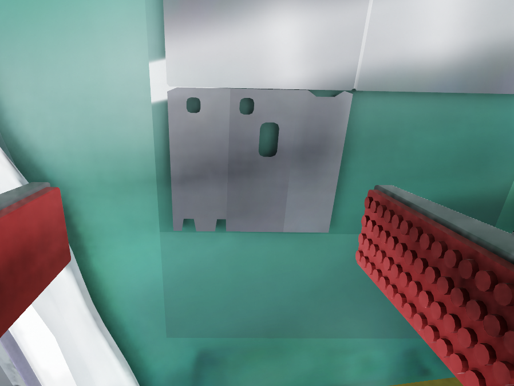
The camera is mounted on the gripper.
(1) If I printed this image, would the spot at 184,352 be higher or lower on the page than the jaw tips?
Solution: lower
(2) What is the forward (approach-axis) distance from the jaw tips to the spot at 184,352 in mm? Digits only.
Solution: 57
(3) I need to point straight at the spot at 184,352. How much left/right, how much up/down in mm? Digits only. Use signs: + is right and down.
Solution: -18, 99
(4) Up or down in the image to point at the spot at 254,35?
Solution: up
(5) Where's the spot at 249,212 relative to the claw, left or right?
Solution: right
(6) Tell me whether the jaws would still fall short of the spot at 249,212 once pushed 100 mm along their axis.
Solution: no
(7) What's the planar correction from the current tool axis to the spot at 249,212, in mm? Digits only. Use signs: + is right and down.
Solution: 15, 14
